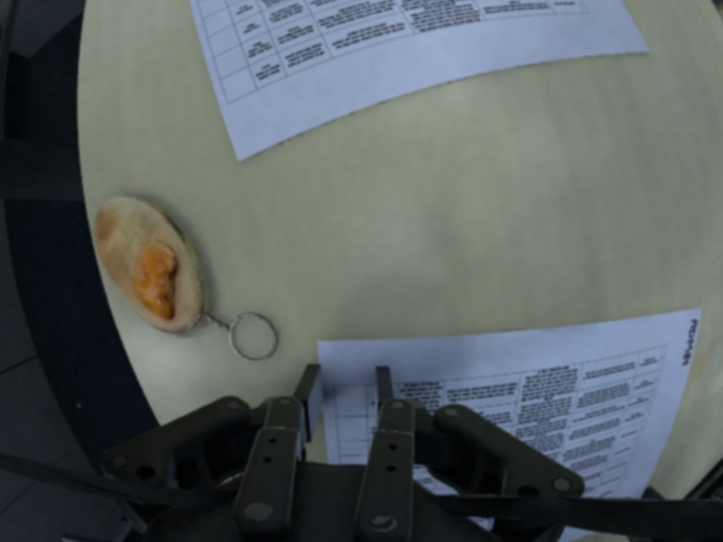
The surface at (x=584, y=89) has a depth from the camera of 0.137 m.
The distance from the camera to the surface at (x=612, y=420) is 0.161 m.
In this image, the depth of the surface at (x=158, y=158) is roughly 0.143 m.
